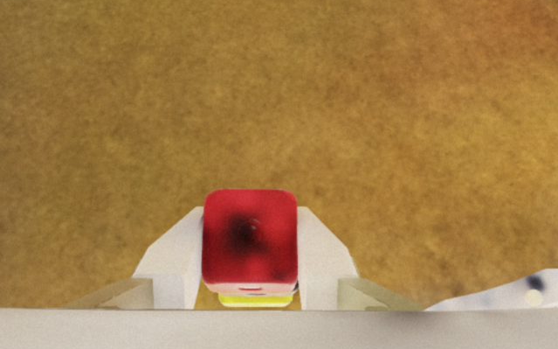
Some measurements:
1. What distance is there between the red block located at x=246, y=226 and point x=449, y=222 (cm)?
About 15.9 cm
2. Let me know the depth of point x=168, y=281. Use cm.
About 13.7 cm
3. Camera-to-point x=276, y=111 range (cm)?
About 31.2 cm
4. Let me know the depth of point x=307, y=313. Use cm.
About 10.3 cm
